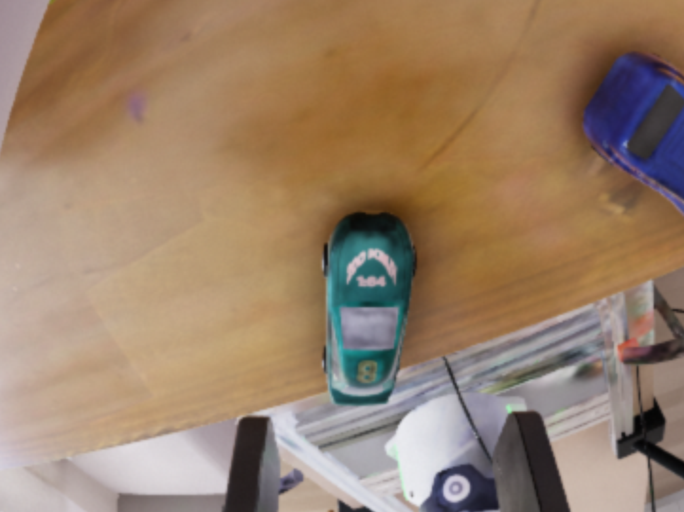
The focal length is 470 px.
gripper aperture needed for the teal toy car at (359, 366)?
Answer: roughly 0.9 in
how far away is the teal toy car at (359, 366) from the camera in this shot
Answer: roughly 5.3 in
